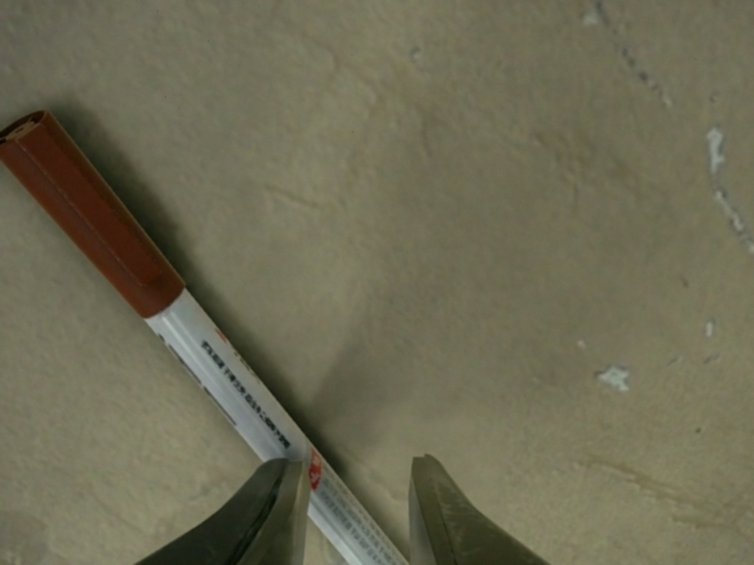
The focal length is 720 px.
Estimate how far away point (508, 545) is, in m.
0.09
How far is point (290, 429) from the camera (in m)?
0.15
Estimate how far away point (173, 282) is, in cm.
13.9
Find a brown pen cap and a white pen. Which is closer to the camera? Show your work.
Brown pen cap: at (119, 240), depth ≈ 13.0 cm
White pen: at (264, 430), depth ≈ 15.2 cm
Comparison: 13.0 < 15.2
Closer: brown pen cap
